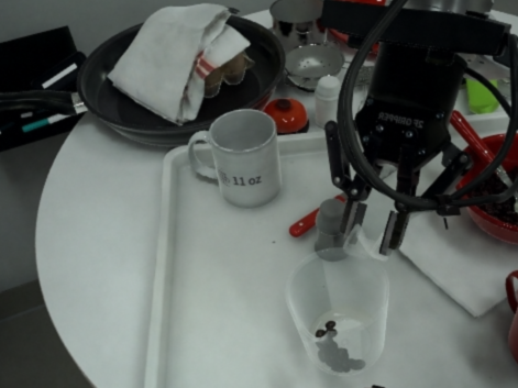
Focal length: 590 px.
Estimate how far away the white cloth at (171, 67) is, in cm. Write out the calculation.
Actual size ≈ 18.9 cm
Endpoints: (143, 106), (218, 4)
Size in the image = sqrt((218 - 143)^2 + (106 - 4)^2) = 127 px
Depth = focal length * actual size / size in the image = 590 * 18.9 / 127 = 87.8 cm
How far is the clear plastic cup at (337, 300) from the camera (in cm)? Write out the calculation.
Actual size ≈ 10.6 cm
Endpoints: (337, 247), (337, 374)
Size in the image = 374 - 247 = 127 px
Depth = focal length * actual size / size in the image = 590 * 10.6 / 127 = 49.2 cm
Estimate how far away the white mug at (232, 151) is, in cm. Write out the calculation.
Actual size ≈ 11.9 cm
Endpoints: (229, 112), (238, 207)
Size in the image = sqrt((238 - 229)^2 + (207 - 112)^2) = 95 px
Depth = focal length * actual size / size in the image = 590 * 11.9 / 95 = 73.9 cm
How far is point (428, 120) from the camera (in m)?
0.487
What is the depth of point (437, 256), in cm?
66.8
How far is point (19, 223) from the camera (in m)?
1.342
